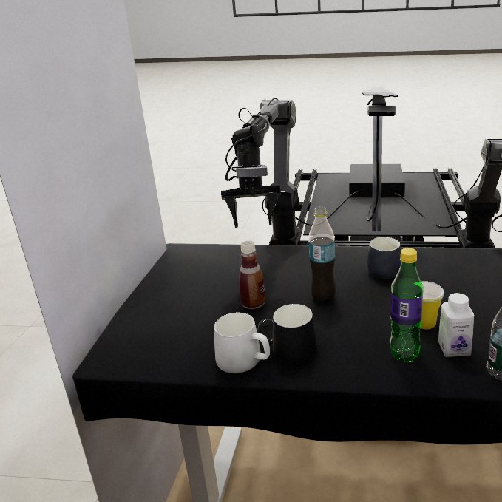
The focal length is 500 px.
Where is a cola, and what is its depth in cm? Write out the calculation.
Pixel: (325, 285)
Edges: (321, 206), (322, 302)
Size in the image = sqrt((322 - 321)**2 + (302 - 206)**2) = 96 px
Physical size ~ 24.0 cm
Distance from the camera = focal length * physical size / size in the image = 500 * 24.0 / 96 = 125.0 cm
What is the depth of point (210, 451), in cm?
147.3
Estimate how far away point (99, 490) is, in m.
1.168
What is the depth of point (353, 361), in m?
1.038
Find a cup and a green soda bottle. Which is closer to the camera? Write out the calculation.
Cup: at (287, 319), depth ~ 109.6 cm
Green soda bottle: at (409, 322), depth ~ 98.3 cm
Compare the depths: 98.3 < 109.6
Answer: green soda bottle
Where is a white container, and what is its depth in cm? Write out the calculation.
Pixel: (452, 314)
Edges: (454, 356), (458, 293)
Size in the image = sqrt((458 - 454)**2 + (356 - 293)**2) = 63 px
Physical size ~ 13.2 cm
Distance from the camera = focal length * physical size / size in the image = 500 * 13.2 / 63 = 104.8 cm
